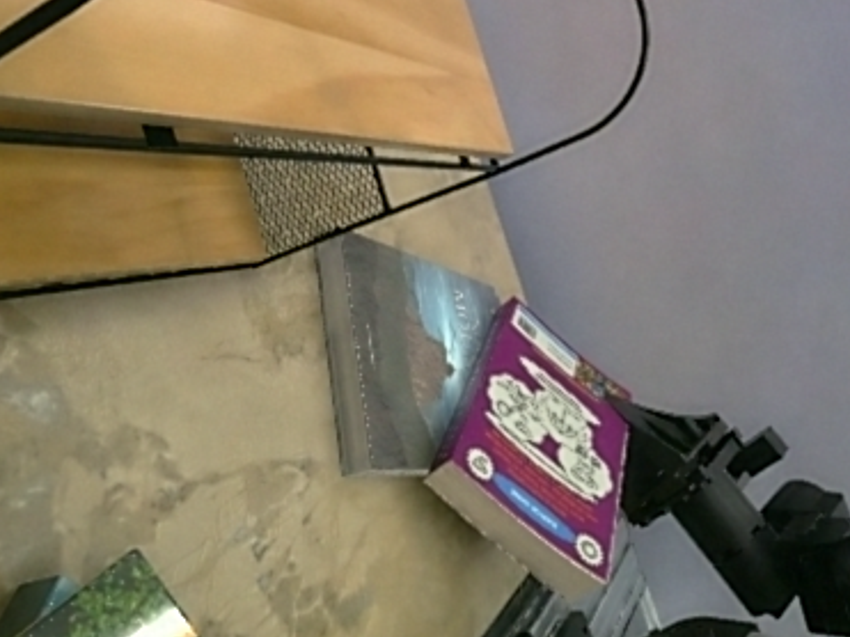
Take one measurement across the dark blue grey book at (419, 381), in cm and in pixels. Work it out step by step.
True size ≈ 14.6 cm
Edge pixels: (404, 252), (429, 467)
Size in the image = √((429 − 404)² + (467 − 252)²) = 216 px
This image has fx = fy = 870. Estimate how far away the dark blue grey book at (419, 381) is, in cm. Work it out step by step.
Distance = focal length × true size ÷ size in the image = 870 × 14.6 ÷ 216 = 58.8 cm
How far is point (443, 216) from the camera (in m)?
0.727
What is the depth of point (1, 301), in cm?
34.3
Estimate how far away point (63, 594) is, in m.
0.303
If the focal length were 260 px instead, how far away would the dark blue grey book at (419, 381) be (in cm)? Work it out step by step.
Distance = focal length × true size ÷ size in the image = 260 × 14.6 ÷ 216 = 17.6 cm
